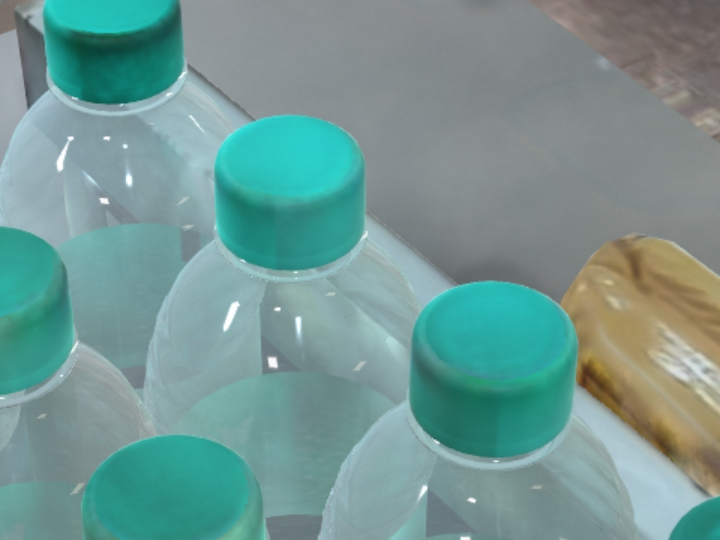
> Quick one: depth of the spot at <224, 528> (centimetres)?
It's 33.8 centimetres away.
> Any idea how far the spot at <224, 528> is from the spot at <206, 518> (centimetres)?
About 0.4 centimetres.
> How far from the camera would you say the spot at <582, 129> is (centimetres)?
Approximately 77.0 centimetres.
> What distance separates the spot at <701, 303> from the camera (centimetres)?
Depth: 47.6 centimetres.
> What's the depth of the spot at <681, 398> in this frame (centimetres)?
Around 45.1 centimetres.
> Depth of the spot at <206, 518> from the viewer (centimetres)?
About 34.0 centimetres from the camera.
